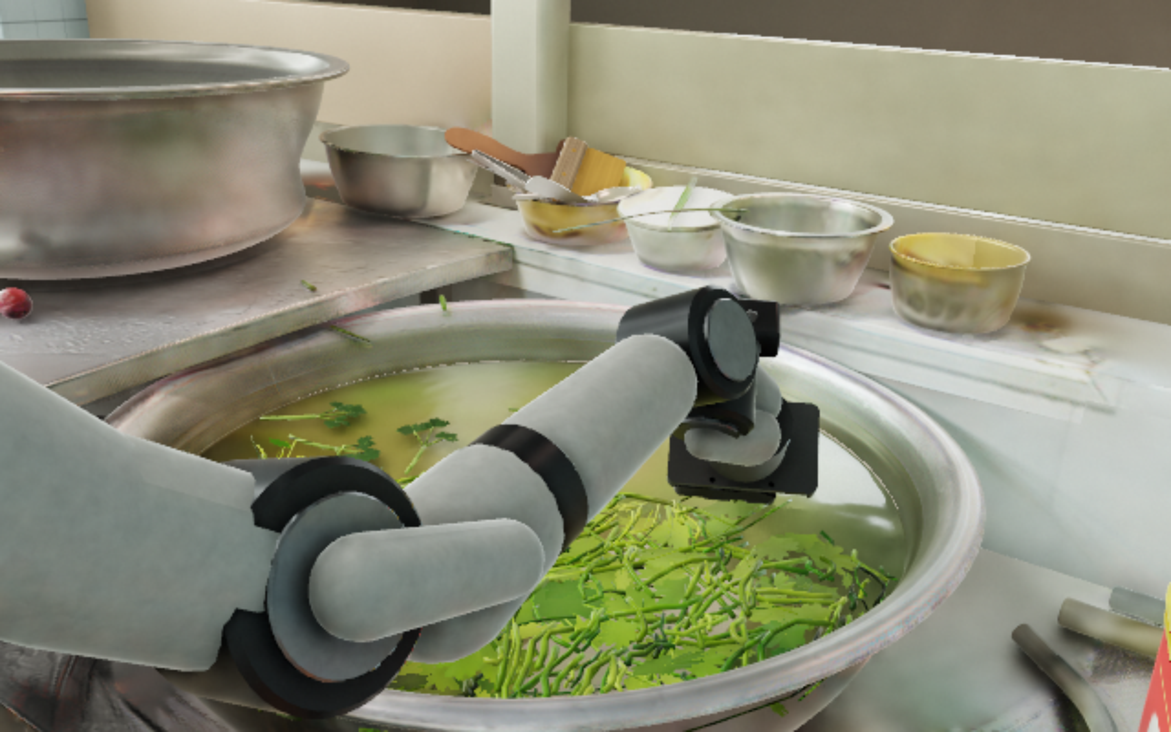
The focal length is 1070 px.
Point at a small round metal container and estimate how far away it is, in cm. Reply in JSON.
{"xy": [963, 273], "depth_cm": 95.6}
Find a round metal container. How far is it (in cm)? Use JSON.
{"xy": [818, 264], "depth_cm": 102.2}
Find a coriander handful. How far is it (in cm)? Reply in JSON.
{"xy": [606, 628], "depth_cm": 66.8}
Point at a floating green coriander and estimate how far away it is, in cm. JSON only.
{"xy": [774, 548], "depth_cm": 76.3}
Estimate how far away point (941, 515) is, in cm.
72.8
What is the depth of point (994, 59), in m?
1.063
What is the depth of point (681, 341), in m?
0.562
